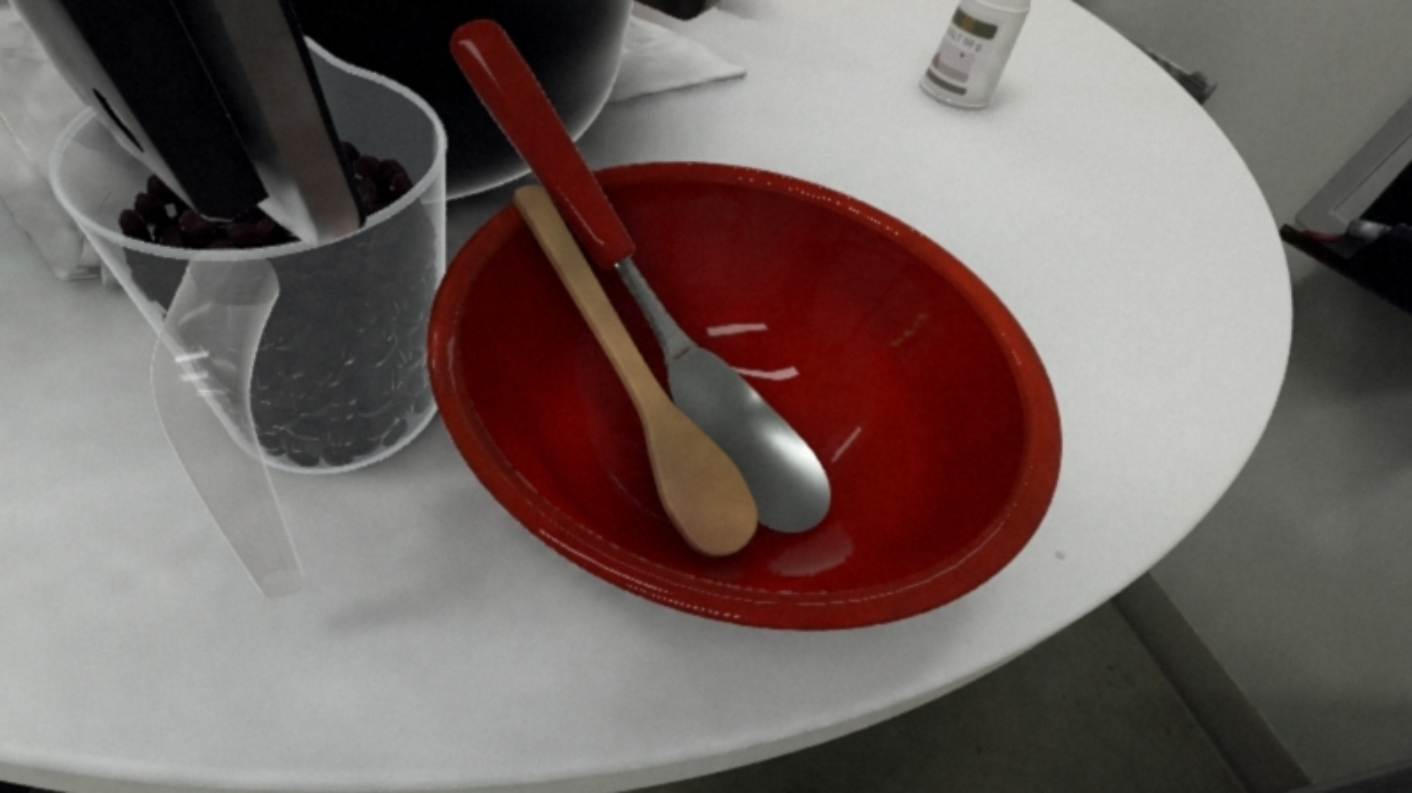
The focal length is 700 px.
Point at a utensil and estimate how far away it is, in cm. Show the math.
Location: (776, 474)
Opposite edges: (456, 31), (813, 526)
Span in pixels = √((813 − 456)² + (526 − 31)²) = 610 px
Physical span ≈ 17.7 cm
Distance from the camera = focal length × physical span ÷ span in pixels = 700 × 17.7 ÷ 610 = 20.3 cm
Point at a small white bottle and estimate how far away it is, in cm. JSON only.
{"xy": [983, 32], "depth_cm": 38.0}
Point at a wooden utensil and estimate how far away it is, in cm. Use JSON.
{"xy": [689, 492], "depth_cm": 18.9}
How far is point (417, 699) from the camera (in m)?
0.17
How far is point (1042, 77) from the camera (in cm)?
45.5
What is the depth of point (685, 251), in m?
0.24
